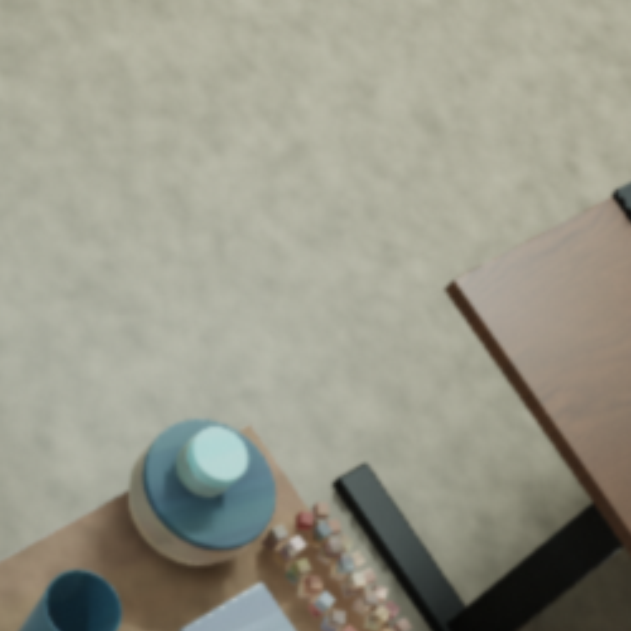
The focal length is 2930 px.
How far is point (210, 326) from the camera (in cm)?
490.0
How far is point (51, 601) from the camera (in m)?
3.535
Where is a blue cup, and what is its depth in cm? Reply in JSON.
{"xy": [82, 617], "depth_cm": 355.0}
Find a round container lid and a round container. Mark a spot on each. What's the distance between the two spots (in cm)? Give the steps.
Round container lid: at (230, 518), depth ≈ 374.6 cm
Round container: at (188, 551), depth ≈ 372.8 cm
Gap across the image ≈ 6.7 cm
Depth gap = 374.6 - 372.8 = 1.8 cm
Total distance = √(gap across the image² + depth gap²) = √(6.7² + 1.8²) = 6.9 cm
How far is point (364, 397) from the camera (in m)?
4.985
